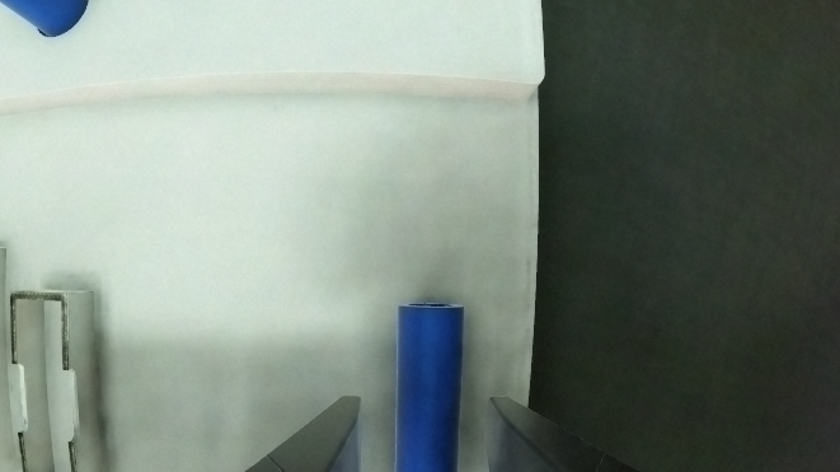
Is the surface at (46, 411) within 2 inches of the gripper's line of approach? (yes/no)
No

